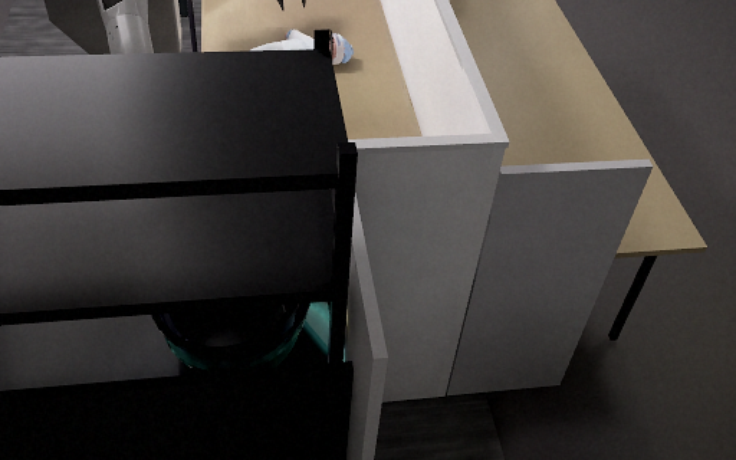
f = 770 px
(1) how far away is pixel (375, 22) from pixel (91, 266)
[A] 1.0 metres
[B] 2.1 metres
Solution: [B]
(2) how far away is pixel (690, 373) from pixel (76, 86)
[A] 2.5 metres
[B] 9.7 metres
[C] 6.2 metres
[D] 4.0 metres
Solution: [A]
(3) how far away is pixel (531, 403) from pixel (555, 210)
[A] 0.3 metres
[B] 1.0 metres
[C] 0.6 metres
Solution: [B]
(4) Would you say pixel (690, 373) or pixel (555, 210) is farther from the camera?
[A] pixel (690, 373)
[B] pixel (555, 210)
Solution: [A]
(5) Which is at a greater distance from the camera, pixel (375, 22) or pixel (531, 403)?
[A] pixel (531, 403)
[B] pixel (375, 22)
Solution: [B]
(6) Need the closer of pixel (91, 266) and pixel (511, 305) to the camera.
[A] pixel (511, 305)
[B] pixel (91, 266)
Solution: [B]
(7) what is distance of pixel (76, 86) to the camera
[A] 0.9 metres
[B] 1.6 metres
[C] 0.5 metres
[D] 3.1 metres
Solution: [B]
